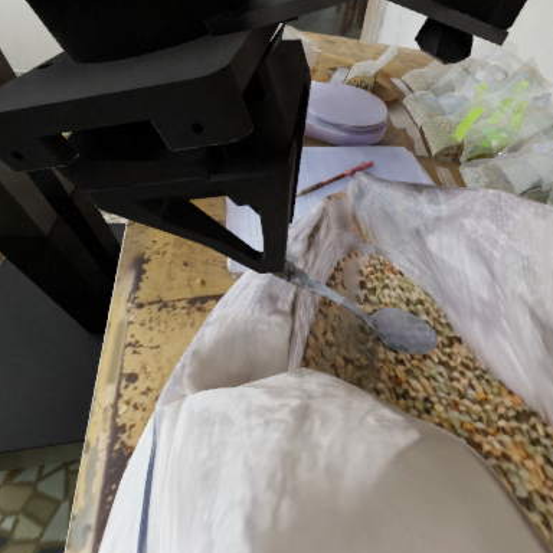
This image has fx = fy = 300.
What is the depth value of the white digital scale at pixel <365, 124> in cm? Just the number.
43.2
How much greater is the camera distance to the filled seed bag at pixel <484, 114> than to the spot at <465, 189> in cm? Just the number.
23.6
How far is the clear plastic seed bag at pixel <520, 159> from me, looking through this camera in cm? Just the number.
36.4
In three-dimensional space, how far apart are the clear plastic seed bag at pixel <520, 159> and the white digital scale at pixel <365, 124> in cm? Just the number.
24.9
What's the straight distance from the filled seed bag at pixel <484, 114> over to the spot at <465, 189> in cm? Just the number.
39.1
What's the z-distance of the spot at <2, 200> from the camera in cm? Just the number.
50.7
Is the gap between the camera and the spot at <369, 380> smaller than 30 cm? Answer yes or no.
yes
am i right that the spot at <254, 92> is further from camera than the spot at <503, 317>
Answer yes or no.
no
